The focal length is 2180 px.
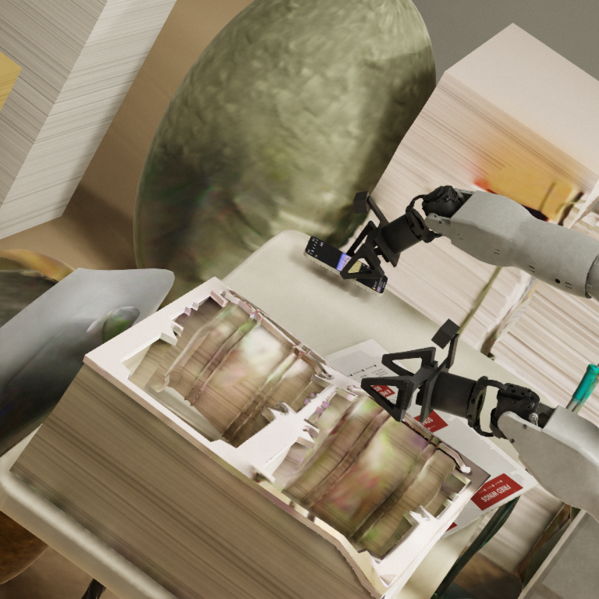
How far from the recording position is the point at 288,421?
3069 mm

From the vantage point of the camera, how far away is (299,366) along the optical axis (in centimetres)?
328.3

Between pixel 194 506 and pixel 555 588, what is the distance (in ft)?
2.296

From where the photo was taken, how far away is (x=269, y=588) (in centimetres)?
293.1

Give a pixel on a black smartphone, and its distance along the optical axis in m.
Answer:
[317, 249], 3.979 m

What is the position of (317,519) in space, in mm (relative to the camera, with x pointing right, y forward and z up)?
(24, 2883, -291)

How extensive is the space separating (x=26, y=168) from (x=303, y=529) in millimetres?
2183

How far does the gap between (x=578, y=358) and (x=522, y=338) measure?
133 millimetres

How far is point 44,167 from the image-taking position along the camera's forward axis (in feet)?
16.342

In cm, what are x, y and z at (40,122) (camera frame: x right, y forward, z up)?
(-57.1, 481.6, 39.0)

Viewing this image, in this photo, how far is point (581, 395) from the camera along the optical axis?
14.032 feet

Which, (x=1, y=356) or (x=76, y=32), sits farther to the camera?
(x=76, y=32)

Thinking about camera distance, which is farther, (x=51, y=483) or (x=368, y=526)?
(x=368, y=526)

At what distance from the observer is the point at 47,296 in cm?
331.8

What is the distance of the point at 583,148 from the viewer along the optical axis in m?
4.586

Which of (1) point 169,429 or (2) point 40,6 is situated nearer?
(1) point 169,429

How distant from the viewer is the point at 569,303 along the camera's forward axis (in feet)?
15.423

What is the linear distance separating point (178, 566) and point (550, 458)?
549 mm
